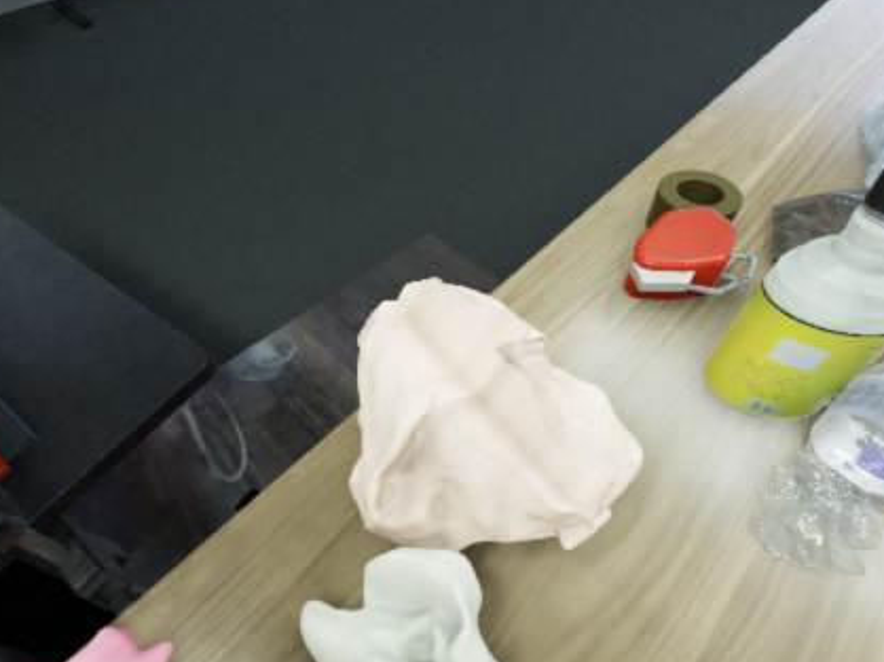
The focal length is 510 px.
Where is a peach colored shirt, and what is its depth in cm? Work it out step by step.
Position in the image: (544, 451)
Endpoints: (359, 409), (623, 425)
Size in pixels = sqrt((623 - 359)^2 + (425 - 409)^2) = 264 px
Physical size ≈ 17.2 cm
Distance from the camera = focal length * physical size / size in pixels = 510 * 17.2 / 264 = 33.2 cm
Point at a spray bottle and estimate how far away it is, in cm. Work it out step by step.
Position in the image: (832, 286)
Endpoints: (782, 258), (873, 359)
Size in pixels = sqrt((873 - 782)^2 + (359 - 258)^2) = 136 px
Physical size ≈ 9.0 cm
Distance from the camera = focal length * physical size / size in pixels = 510 * 9.0 / 136 = 33.8 cm
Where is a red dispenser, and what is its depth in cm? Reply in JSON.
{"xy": [688, 216], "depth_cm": 50.4}
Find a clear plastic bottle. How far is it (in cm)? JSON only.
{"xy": [868, 424], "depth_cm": 34.5}
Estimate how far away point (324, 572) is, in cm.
36.6
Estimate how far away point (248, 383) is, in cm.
131.4
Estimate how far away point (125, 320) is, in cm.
47.8
